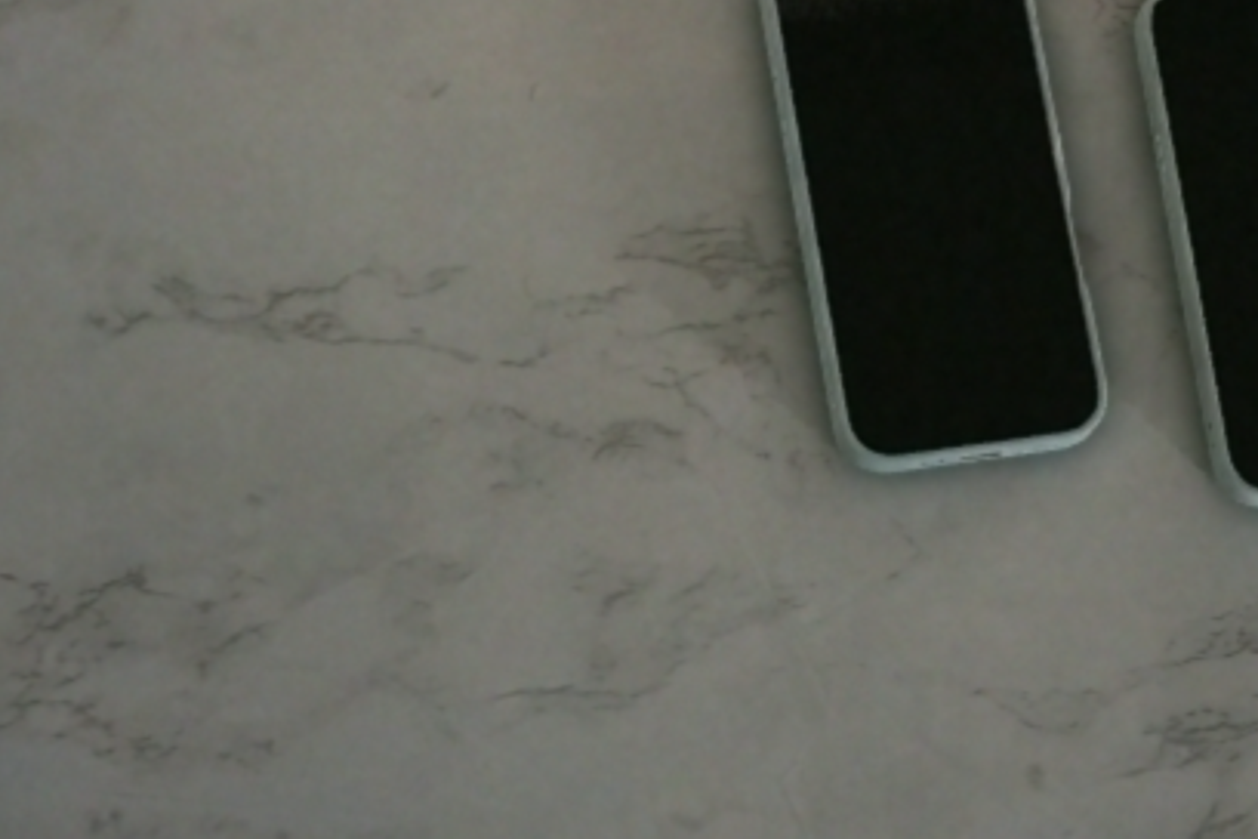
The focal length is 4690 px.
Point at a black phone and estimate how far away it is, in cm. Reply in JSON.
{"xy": [886, 50], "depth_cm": 129.2}
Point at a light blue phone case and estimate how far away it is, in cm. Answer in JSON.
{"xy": [1163, 146], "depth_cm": 130.2}
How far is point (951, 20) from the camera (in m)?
1.299
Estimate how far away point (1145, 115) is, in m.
1.316
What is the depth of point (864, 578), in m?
1.252
